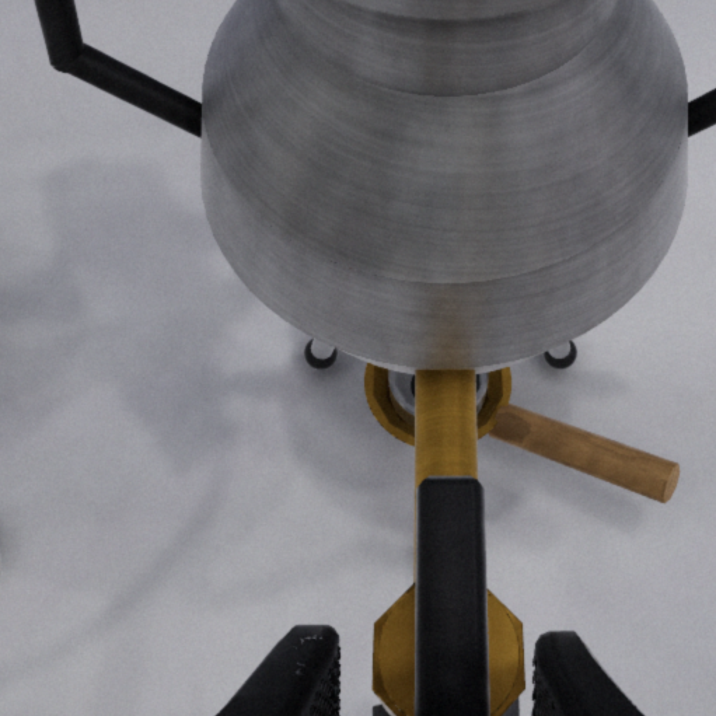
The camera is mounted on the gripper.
1. Are my fingertips within 4 centimetres of the surface at (423, 460)?
no
2. how far is the wooden-handled container near (584, 458) off the gripper centerline, left or right?
right: 4.9 centimetres
3. Tell me the gap between the fingertips and the surface at (171, 674).
23.5 centimetres
4. What is the remaining forward travel for the fingers to reach the wooden-handled container near (584, 458)?
18.0 centimetres
